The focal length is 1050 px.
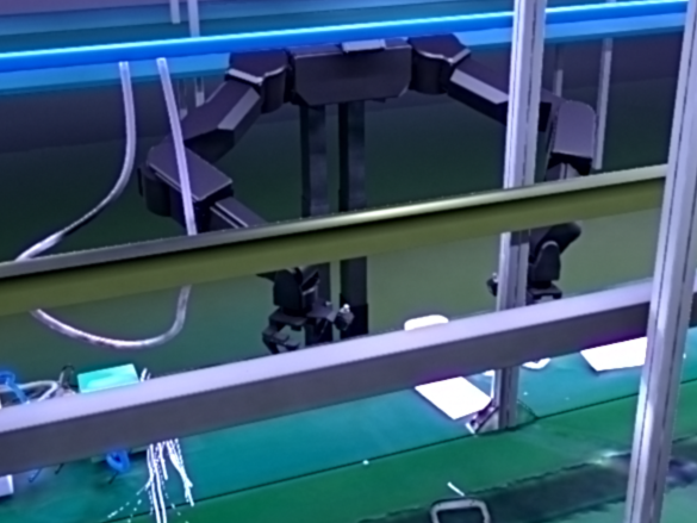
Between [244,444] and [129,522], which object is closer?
[129,522]

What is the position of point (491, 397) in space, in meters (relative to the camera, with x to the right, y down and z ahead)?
(0.251, 0.238, 1.844)

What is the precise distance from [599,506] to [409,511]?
0.300 m

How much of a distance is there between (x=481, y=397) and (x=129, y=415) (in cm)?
93.2

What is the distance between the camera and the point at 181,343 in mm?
3632

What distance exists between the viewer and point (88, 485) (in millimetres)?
1729

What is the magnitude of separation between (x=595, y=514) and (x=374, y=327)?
2098mm

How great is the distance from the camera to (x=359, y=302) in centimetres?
262.3

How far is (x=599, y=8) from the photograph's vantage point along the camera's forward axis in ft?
5.222

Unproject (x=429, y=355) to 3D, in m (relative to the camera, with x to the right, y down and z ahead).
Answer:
(0.094, 0.108, 1.213)

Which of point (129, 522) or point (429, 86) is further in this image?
point (429, 86)

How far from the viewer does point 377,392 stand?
121.1cm

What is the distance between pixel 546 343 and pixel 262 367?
345 millimetres

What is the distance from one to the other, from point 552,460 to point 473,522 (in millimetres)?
209

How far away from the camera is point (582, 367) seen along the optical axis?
6.579 ft

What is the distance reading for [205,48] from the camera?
142.0 cm

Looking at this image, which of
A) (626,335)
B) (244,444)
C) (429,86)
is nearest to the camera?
(626,335)

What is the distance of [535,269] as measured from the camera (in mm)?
2007

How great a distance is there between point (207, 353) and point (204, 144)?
1.639 metres

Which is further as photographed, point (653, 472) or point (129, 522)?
point (129, 522)

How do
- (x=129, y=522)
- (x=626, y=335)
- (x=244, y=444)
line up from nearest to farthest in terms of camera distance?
1. (x=626, y=335)
2. (x=129, y=522)
3. (x=244, y=444)

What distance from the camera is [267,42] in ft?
4.736

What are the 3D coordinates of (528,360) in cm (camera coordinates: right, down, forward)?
(21.8, 12.0, 126.6)
